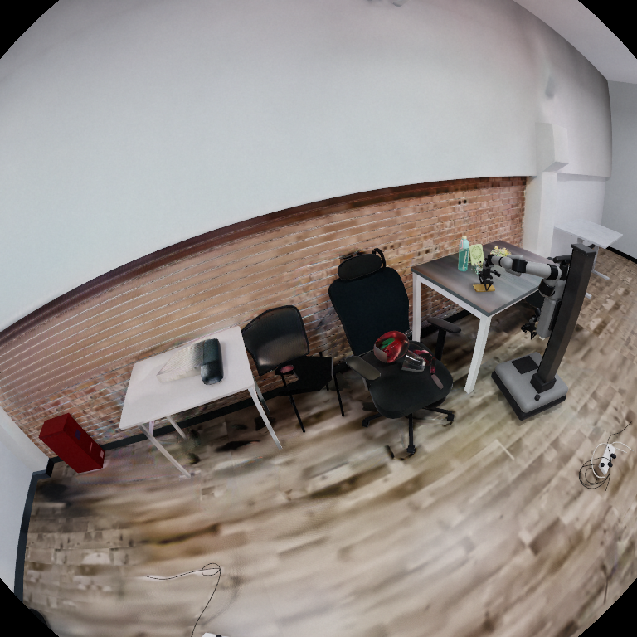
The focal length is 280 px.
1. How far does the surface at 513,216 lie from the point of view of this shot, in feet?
7.7 feet
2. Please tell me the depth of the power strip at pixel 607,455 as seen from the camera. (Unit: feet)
3.4 feet
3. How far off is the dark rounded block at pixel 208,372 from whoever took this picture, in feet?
4.5 feet
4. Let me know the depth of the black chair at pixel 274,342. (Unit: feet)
6.2 feet
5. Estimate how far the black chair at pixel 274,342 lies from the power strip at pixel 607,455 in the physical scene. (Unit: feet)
8.4 feet
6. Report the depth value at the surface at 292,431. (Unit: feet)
6.4 feet
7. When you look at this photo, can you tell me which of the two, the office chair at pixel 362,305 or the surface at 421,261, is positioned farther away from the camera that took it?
the surface at 421,261
